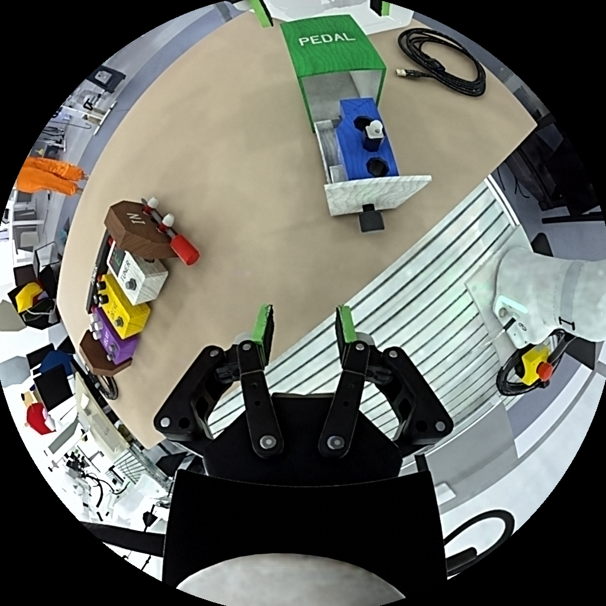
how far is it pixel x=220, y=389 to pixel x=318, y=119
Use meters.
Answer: About 0.287 metres.
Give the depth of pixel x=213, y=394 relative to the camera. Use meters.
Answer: About 0.112 metres.
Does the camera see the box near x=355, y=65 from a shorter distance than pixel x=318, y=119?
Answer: Yes.
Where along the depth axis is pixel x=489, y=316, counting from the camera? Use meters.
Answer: About 0.321 metres.
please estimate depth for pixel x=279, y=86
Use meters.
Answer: About 0.185 metres.
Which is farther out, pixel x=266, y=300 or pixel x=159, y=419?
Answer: Pixel x=266, y=300.
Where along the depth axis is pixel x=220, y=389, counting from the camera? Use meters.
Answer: About 0.116 metres.
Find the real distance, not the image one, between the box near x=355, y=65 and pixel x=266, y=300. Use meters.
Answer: About 0.257 metres.
